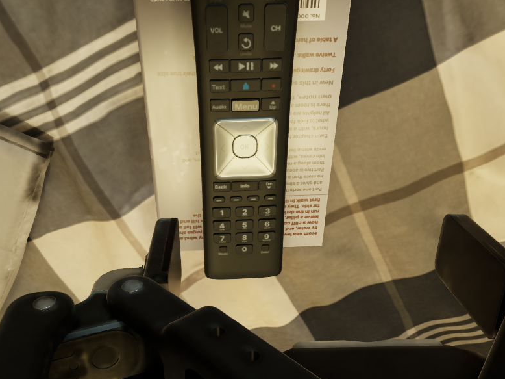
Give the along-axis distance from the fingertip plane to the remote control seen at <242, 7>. 8.5 centimetres or so.
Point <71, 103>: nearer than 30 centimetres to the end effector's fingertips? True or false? true
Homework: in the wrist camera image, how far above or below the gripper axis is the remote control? Approximately 6.7 centimetres up.
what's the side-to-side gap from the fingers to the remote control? Estimate: 1.7 centimetres to the left.
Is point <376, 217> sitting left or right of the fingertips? Should be right.
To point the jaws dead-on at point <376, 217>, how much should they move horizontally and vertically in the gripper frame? To center point <376, 217> on the tool axis, the gripper moves 8.4 centimetres to the right and 7.3 centimetres down.
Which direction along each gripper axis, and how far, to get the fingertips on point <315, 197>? Shift 3.1 centimetres to the right, 4.1 centimetres down and 12.3 centimetres forward.
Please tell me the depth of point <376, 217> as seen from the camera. 35.1 centimetres, roughly.
